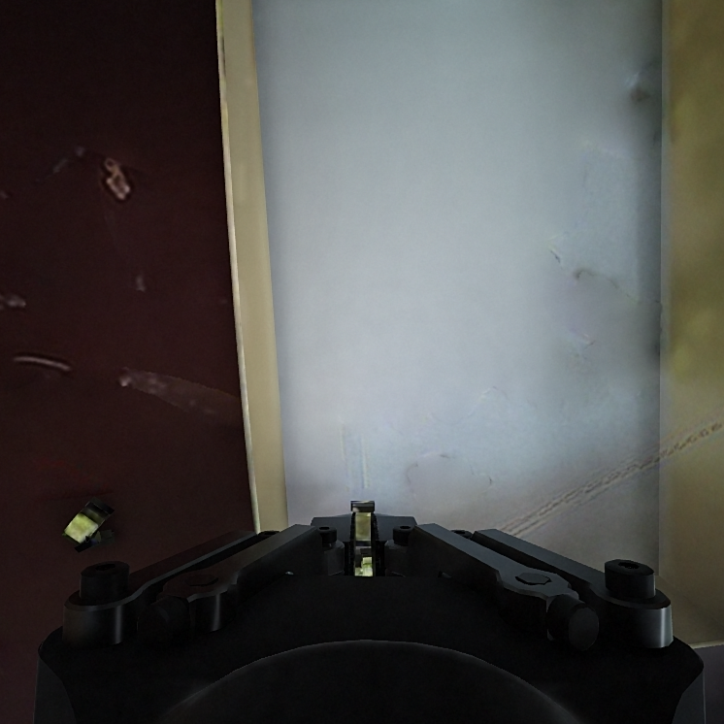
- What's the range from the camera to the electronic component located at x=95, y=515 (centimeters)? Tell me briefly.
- Estimated at 18.2 cm.
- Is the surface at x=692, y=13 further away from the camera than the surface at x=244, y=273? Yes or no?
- yes
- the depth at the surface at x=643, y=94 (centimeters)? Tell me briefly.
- 18.4 cm from the camera.
